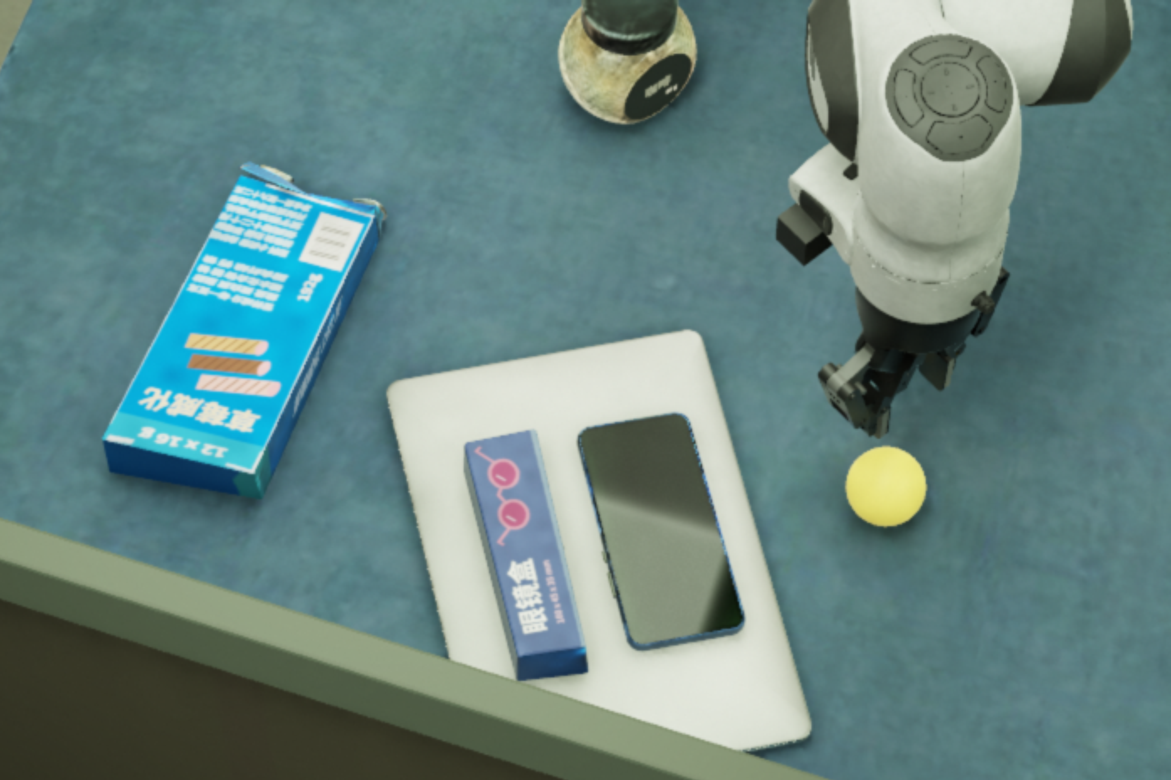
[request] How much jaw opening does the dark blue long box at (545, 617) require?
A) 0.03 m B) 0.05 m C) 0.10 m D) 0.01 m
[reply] B
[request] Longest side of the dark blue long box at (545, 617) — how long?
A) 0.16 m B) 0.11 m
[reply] A
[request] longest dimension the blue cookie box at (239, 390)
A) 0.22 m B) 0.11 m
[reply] A
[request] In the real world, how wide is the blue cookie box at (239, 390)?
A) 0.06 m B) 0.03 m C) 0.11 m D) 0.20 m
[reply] C
